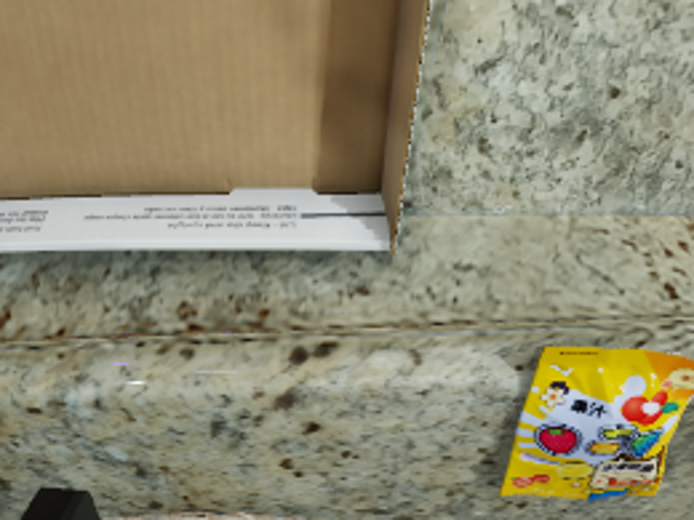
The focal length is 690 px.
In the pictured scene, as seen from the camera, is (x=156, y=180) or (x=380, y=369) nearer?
(x=380, y=369)

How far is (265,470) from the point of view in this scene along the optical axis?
0.335 m

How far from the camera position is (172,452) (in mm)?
321

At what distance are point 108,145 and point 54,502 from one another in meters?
0.286

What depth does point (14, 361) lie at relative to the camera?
295 mm

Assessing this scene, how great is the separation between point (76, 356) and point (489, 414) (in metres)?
0.190

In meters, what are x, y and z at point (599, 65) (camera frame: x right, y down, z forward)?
(0.117, -0.095, 0.308)

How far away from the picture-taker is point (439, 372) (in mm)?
289

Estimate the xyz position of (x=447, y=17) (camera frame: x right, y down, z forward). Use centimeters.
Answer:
(4.2, -10.9, 29.4)

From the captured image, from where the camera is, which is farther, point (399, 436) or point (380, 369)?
point (399, 436)

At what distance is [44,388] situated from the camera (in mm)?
291

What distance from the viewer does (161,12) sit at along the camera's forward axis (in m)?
0.288

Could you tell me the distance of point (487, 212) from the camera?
1.223 ft

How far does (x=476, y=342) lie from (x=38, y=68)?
0.241m

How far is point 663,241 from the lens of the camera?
1.168ft

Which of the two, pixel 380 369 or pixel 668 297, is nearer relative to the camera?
pixel 380 369

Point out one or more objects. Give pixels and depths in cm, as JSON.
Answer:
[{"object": "yellow sachet", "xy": [607, 428], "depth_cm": 28.2}]

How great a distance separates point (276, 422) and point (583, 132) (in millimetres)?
207
